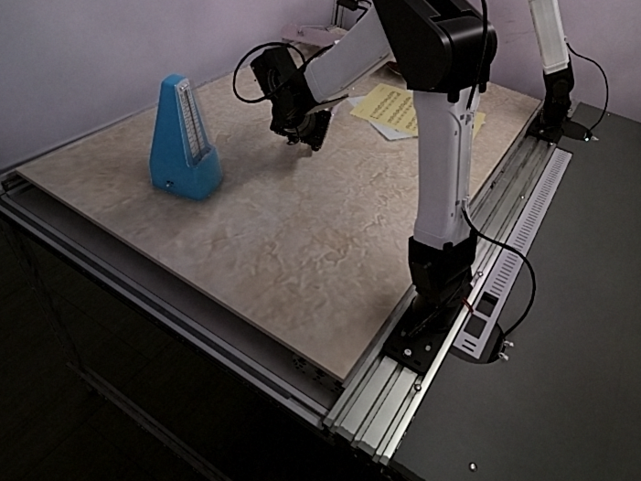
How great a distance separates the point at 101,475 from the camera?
116.9 centimetres

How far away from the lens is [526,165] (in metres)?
1.04

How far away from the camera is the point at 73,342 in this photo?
1.16 meters

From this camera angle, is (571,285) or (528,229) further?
(528,229)

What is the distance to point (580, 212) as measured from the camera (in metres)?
0.92

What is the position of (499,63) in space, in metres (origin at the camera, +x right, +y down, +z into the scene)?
(0.549, -0.541, 1.390)

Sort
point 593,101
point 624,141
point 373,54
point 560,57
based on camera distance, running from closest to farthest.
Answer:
point 373,54
point 560,57
point 624,141
point 593,101

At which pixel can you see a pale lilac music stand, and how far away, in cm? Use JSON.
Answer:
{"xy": [306, 37], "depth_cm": 125.2}

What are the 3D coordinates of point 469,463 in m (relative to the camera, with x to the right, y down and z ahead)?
(0.177, 0.264, 0.529)

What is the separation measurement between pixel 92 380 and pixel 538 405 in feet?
3.54

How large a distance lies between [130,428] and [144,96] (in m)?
0.89

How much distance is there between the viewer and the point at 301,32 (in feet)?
4.09

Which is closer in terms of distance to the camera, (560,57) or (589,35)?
(560,57)

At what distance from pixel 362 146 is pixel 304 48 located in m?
0.54

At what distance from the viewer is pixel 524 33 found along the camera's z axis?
1.31 meters

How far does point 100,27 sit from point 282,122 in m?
0.45

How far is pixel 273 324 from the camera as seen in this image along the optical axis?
0.65 metres

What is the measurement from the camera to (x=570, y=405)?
60.0 centimetres
